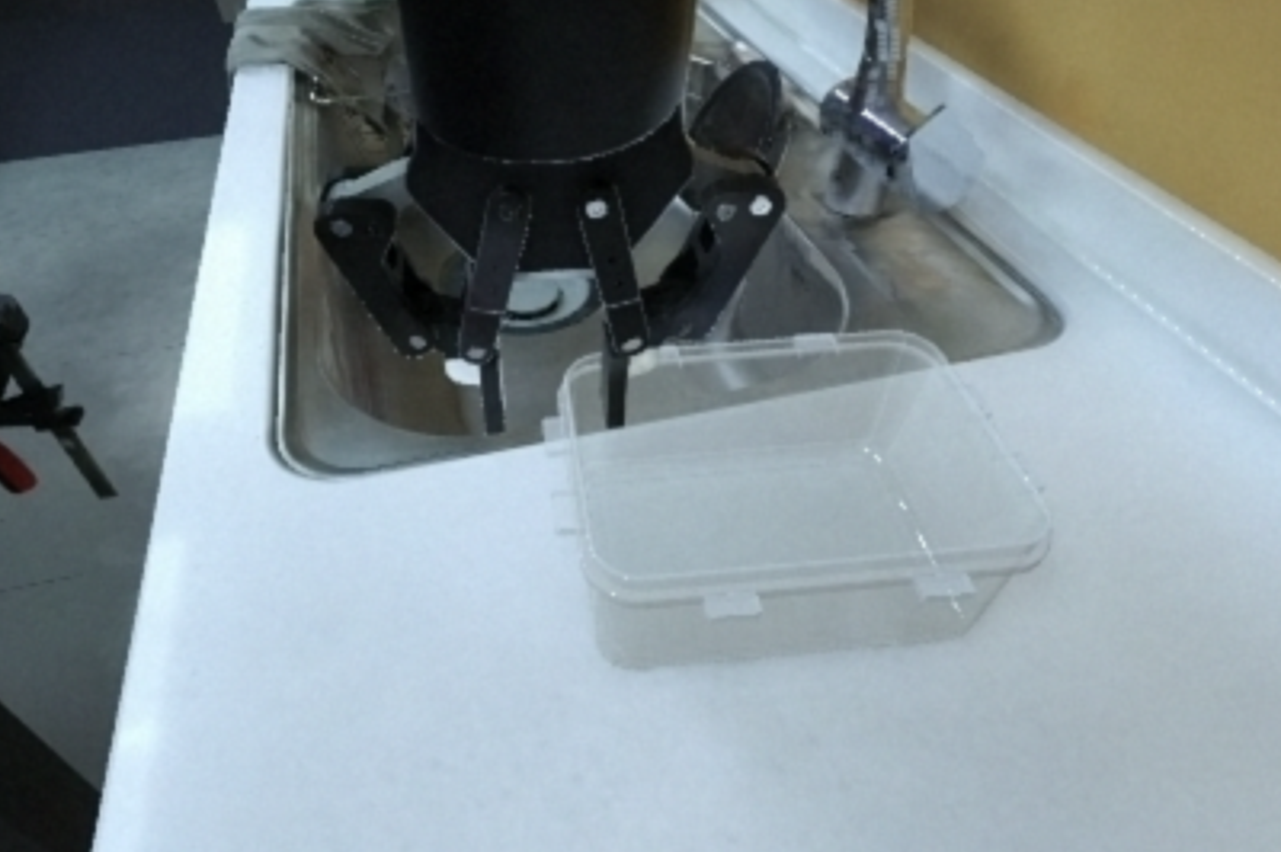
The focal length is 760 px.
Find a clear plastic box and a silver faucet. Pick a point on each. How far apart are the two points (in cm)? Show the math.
Clear plastic box: pixel (731, 542), depth ~ 36.4 cm
Silver faucet: pixel (853, 184), depth ~ 57.4 cm
Offset across the image ~ 26.0 cm
Depth offset = 57.4 - 36.4 = 21.0 cm
Straight-line distance = sqrt(offset across the image**2 + depth offset**2) = sqrt(26.0**2 + 21.0**2) = 33.4 cm
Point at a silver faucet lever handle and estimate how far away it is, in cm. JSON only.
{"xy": [943, 161], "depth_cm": 47.9}
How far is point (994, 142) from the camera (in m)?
0.592
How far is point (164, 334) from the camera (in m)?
1.831
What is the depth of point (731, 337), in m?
0.745
